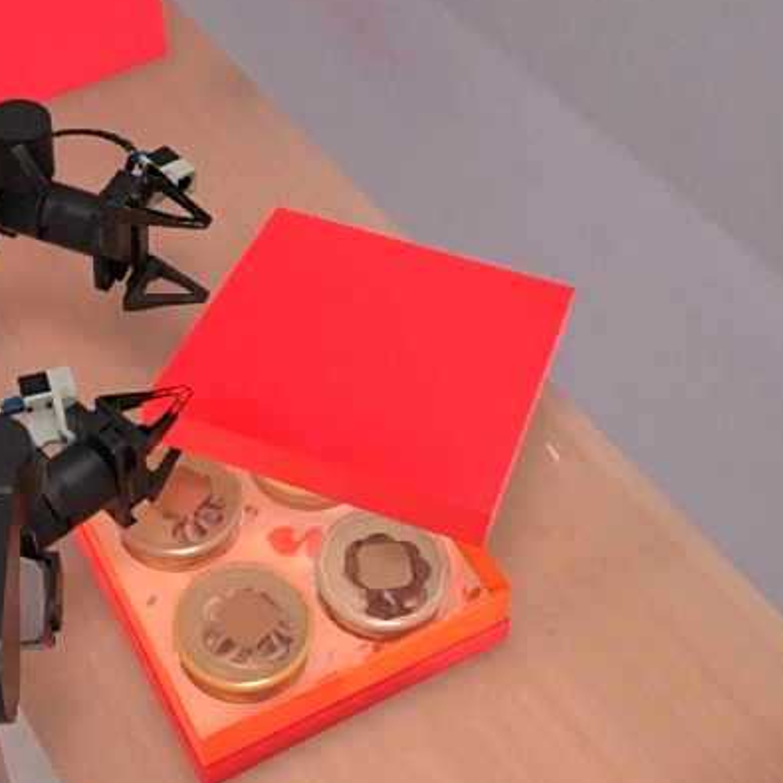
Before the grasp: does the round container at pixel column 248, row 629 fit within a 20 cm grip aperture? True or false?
True

